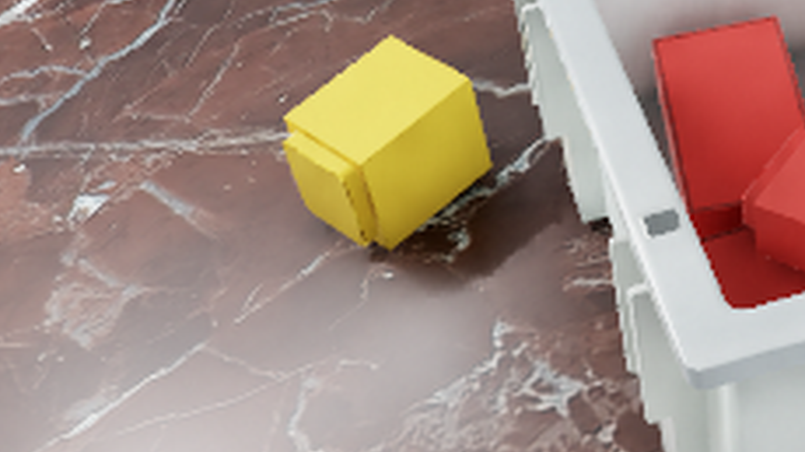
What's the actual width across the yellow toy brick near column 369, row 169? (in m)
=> Probably around 0.055 m.
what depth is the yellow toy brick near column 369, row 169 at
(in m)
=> Somewhere near 0.374 m.
